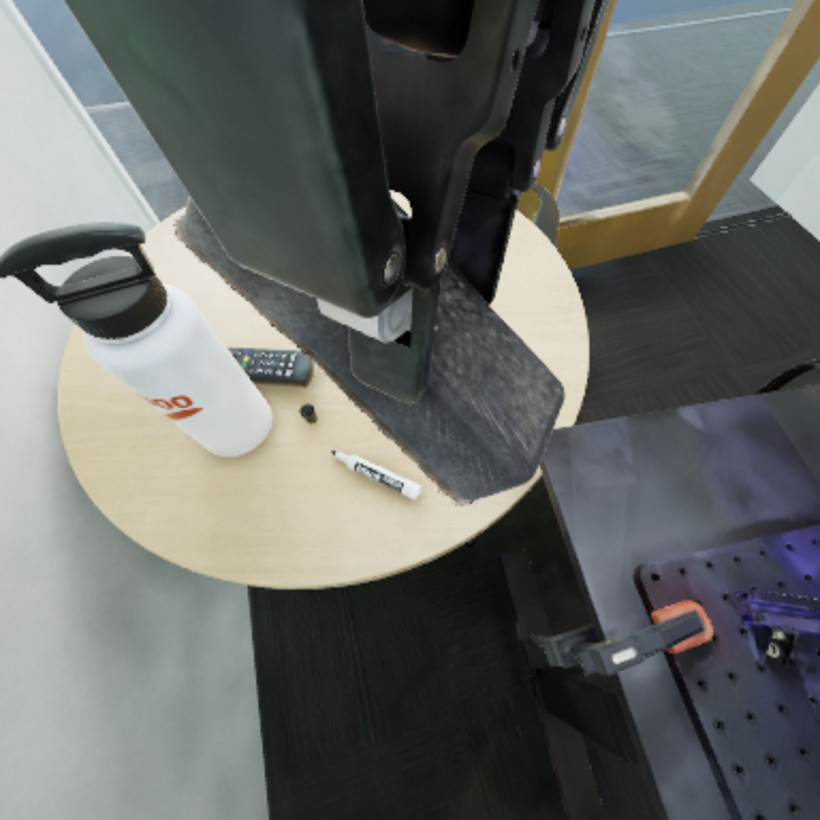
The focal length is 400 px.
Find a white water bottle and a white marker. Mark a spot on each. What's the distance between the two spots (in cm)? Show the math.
White water bottle: pixel (180, 342), depth ≈ 33.0 cm
White marker: pixel (406, 490), depth ≈ 45.3 cm
Offset in the image plane ≈ 23.3 cm
Depth offset = 45.3 − 33.0 = 12.3 cm
Distance = √(offset in the image plane² + depth offset²) = √(23.3² + 12.3²) = 26.3 cm
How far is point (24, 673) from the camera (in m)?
0.409
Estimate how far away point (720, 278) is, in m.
1.559
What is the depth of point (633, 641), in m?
0.284
